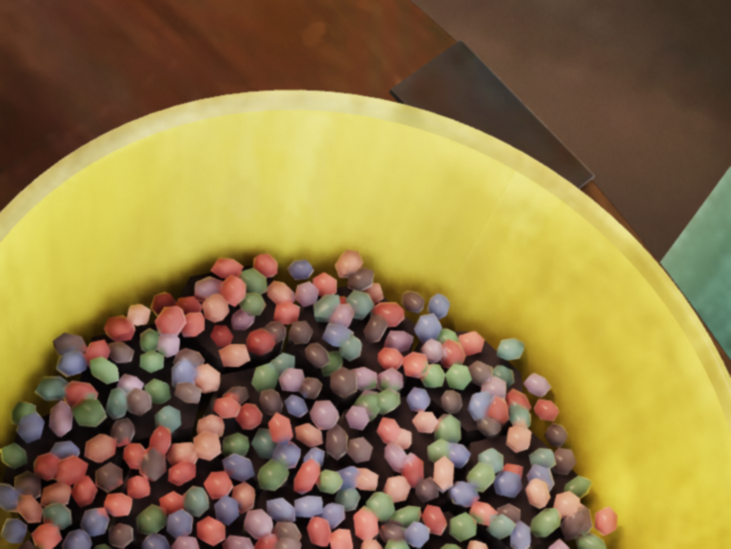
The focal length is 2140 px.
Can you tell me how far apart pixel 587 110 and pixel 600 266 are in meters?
1.009

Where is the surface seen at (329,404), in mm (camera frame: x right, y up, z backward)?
(-8, -28, -463)

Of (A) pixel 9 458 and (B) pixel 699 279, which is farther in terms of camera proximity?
(B) pixel 699 279

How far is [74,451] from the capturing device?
447 mm

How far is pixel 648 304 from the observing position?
1.526ft

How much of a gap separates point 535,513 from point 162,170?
0.363 ft

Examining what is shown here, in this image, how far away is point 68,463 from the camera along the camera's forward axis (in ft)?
1.455

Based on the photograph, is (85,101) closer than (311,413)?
No

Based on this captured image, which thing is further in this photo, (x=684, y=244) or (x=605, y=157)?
(x=605, y=157)

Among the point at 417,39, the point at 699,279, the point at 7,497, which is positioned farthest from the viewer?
the point at 699,279

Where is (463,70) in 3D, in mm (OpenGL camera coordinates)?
(25, 53, -555)

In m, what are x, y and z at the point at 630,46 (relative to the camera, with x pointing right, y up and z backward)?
(0.186, 0.160, -1.502)

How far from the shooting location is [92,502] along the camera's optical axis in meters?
0.446

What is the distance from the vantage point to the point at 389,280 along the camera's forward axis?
0.491 meters

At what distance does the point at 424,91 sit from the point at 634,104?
3.113 ft

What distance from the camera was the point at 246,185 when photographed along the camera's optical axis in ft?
1.543

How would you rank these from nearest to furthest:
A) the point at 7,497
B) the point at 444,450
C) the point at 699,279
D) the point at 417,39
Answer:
the point at 7,497, the point at 444,450, the point at 417,39, the point at 699,279

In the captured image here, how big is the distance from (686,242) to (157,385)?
853 millimetres

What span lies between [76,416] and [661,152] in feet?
3.468

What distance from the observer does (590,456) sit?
481 mm

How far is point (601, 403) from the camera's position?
1.569 ft

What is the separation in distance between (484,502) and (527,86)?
1.015 meters

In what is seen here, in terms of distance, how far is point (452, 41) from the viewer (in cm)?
56.0
